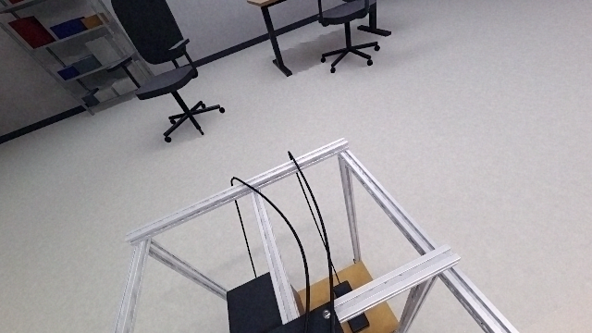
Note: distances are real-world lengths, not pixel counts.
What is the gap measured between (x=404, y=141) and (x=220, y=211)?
1.20 m

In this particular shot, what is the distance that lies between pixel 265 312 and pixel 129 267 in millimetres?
337

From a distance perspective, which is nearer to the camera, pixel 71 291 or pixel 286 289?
pixel 286 289

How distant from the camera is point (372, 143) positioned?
54.65 inches

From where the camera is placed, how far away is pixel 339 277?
809 millimetres

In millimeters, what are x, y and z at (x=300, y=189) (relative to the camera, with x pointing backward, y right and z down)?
(-1275, 24, 133)

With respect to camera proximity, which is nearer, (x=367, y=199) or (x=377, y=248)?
(x=377, y=248)

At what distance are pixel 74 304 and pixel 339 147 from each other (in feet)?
5.19

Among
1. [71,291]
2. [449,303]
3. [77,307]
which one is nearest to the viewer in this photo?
[449,303]

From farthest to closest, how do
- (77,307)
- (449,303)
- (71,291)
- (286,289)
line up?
(71,291)
(77,307)
(449,303)
(286,289)

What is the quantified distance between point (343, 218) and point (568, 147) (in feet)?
3.67

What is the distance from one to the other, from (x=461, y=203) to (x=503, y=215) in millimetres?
145

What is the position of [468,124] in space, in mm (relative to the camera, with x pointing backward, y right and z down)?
(-1298, 1029, -251)

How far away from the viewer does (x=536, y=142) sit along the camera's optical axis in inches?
43.16

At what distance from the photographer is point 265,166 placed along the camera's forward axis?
1.49 m

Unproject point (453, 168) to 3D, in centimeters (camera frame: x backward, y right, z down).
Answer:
(-111.1, 80.5, 1.2)

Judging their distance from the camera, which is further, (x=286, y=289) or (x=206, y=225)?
(x=206, y=225)

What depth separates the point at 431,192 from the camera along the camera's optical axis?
104.9 cm

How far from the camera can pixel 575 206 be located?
85.4 cm

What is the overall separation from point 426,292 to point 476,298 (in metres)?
0.14

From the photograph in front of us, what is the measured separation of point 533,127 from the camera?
1.17m

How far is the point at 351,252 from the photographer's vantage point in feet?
3.12

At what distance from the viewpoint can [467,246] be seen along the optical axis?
0.85m
